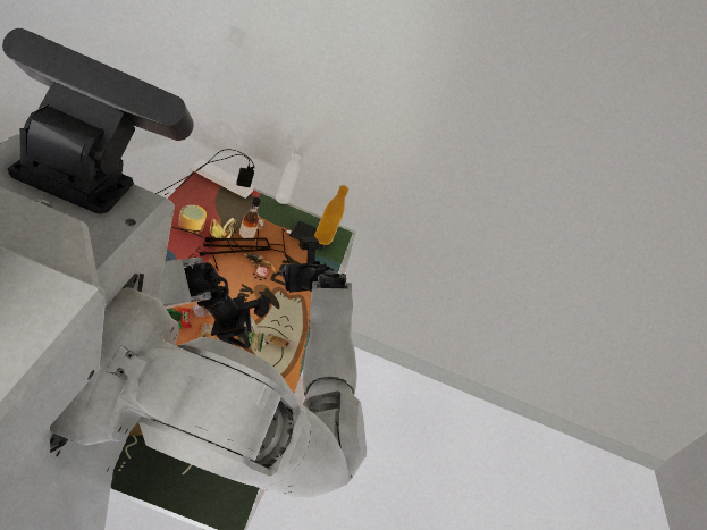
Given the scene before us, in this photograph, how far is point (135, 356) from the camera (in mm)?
491

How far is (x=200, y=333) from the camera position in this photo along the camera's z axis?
1376 mm

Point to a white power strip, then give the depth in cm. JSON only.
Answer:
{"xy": [216, 176], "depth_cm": 183.8}

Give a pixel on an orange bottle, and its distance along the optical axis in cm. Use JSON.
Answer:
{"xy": [336, 210], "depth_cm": 171.2}

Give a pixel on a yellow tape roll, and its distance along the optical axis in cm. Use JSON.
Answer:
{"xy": [195, 224], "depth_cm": 161.7}

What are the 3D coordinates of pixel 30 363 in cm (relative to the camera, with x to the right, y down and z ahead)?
(-18.7, 5.7, 31.4)

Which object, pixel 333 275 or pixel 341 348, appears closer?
pixel 341 348

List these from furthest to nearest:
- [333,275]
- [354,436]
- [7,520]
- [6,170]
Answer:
[333,275] → [354,436] → [6,170] → [7,520]

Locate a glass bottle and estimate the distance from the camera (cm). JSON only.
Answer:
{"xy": [250, 228], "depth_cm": 167.9}

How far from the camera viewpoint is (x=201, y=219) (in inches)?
63.80

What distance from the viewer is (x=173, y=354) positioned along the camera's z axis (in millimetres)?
509

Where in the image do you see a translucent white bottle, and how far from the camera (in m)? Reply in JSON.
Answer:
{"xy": [284, 198], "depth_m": 1.879}

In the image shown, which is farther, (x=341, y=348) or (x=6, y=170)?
(x=341, y=348)

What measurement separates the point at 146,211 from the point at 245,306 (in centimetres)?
70.0

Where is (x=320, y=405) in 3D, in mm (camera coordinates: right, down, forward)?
(-59, 251, 975)

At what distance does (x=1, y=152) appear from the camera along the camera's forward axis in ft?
1.760

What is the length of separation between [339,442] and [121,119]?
1.984ft

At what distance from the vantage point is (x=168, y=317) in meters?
0.557

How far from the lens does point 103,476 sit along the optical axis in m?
0.788

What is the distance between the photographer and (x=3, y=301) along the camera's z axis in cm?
33.1

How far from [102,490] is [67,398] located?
54.3cm

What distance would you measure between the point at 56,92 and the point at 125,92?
0.062 metres
